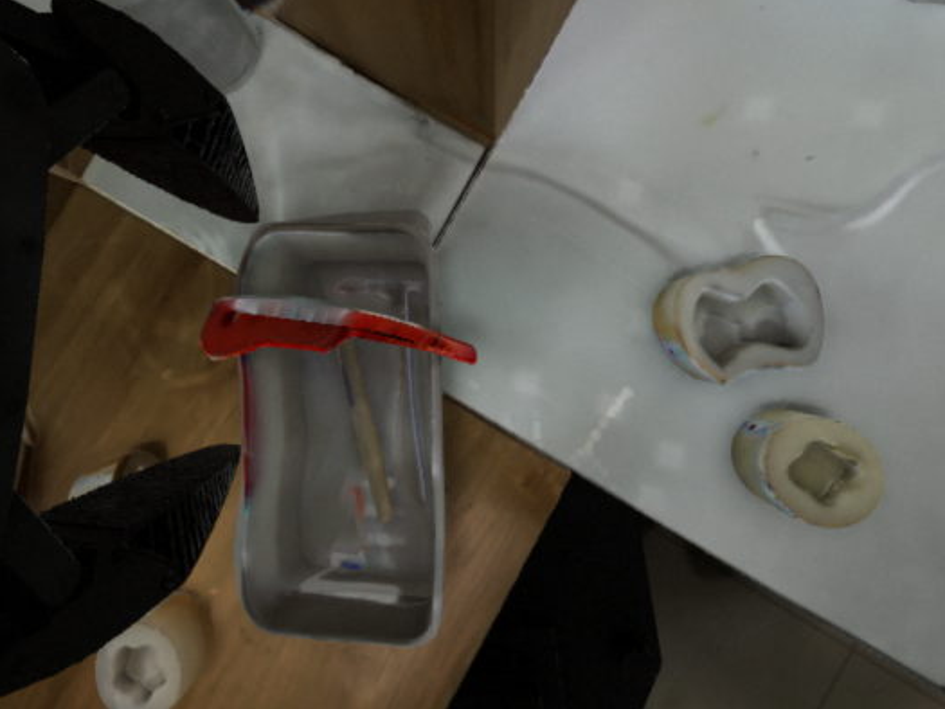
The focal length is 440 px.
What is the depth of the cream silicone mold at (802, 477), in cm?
25.8
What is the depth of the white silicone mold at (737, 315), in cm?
26.6
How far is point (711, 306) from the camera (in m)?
0.291
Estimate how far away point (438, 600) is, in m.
0.258
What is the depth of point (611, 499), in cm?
74.3
